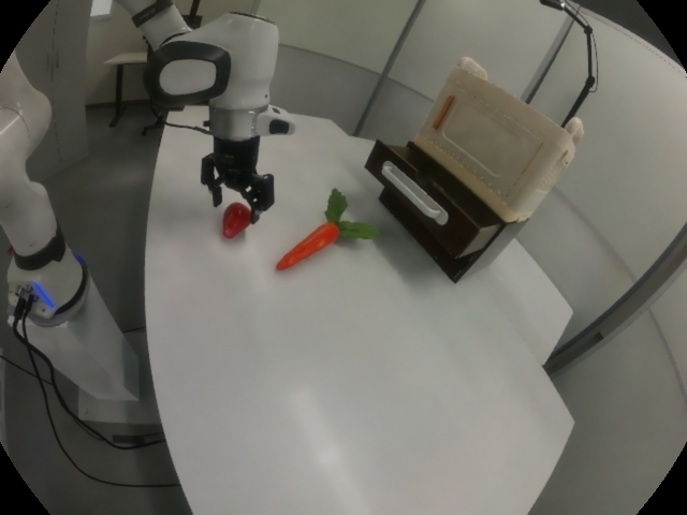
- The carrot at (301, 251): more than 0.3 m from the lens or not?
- Yes.
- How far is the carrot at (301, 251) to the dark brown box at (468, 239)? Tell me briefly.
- Approximately 0.316 m.
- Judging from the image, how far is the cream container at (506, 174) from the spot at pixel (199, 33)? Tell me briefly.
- roughly 0.602 m
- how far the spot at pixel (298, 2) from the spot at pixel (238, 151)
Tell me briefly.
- Close to 1.473 m.
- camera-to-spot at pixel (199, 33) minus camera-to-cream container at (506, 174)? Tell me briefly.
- Close to -0.284 m.
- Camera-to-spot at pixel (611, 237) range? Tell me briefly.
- About 0.748 m.
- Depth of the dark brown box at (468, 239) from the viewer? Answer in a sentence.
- That's 0.470 m.
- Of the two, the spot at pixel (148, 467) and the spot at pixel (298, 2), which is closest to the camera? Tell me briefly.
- The spot at pixel (148, 467), by the look of it.
